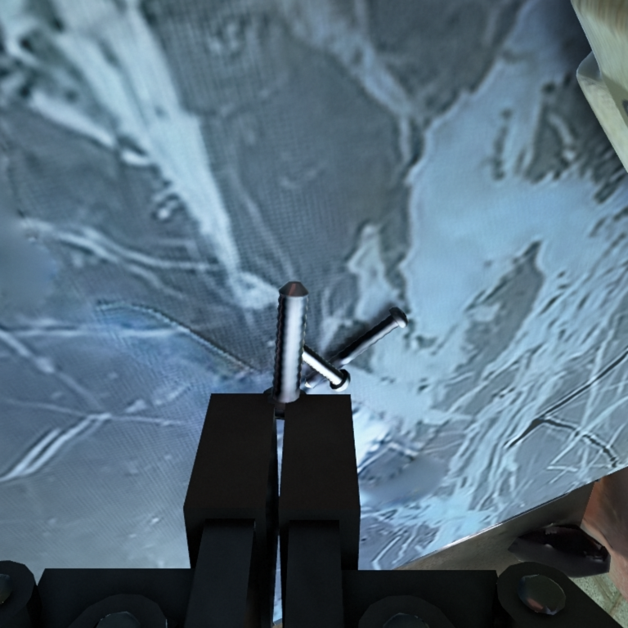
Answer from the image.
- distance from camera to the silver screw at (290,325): 6 cm
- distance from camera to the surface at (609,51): 8 cm
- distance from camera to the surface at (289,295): 6 cm
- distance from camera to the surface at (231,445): 6 cm
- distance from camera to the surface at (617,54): 7 cm
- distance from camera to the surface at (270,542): 6 cm
